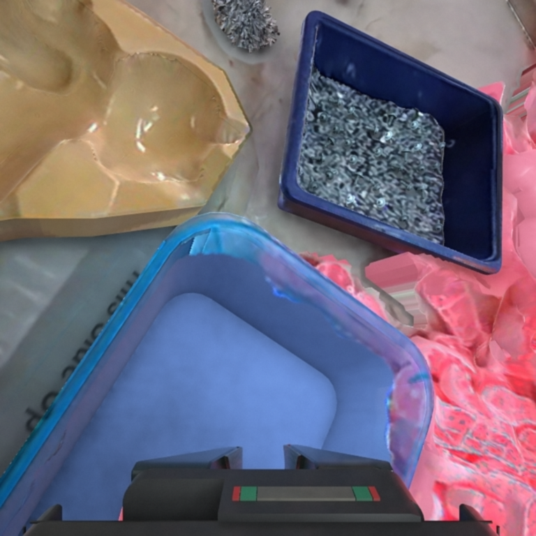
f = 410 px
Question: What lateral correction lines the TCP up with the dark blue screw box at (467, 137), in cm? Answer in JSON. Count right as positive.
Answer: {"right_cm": 17.3}

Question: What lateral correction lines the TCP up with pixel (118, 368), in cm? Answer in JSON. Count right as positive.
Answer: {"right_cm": -7.8}

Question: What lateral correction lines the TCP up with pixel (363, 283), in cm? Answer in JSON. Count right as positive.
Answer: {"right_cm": 7.5}

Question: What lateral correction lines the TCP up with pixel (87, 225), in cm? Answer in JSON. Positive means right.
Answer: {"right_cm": -9.4}

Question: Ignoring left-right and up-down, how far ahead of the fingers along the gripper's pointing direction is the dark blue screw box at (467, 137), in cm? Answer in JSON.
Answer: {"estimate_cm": 17.1}

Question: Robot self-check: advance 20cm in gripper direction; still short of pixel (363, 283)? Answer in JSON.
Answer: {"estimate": false}

